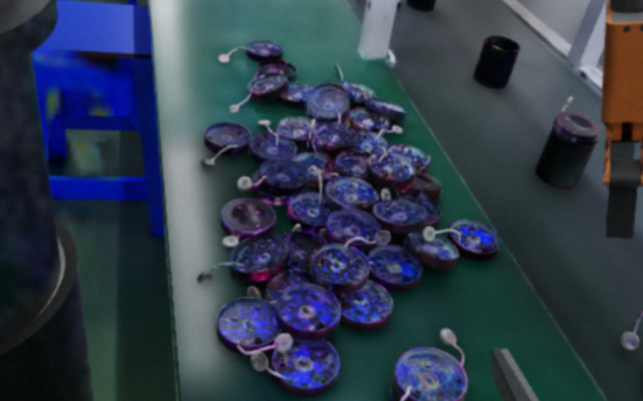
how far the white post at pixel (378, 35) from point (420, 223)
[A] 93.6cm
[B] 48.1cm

[B]

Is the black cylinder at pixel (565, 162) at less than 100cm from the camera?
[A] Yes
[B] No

[A]

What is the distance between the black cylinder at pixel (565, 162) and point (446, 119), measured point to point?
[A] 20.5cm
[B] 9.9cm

[A]

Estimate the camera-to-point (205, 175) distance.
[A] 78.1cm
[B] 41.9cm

[A]

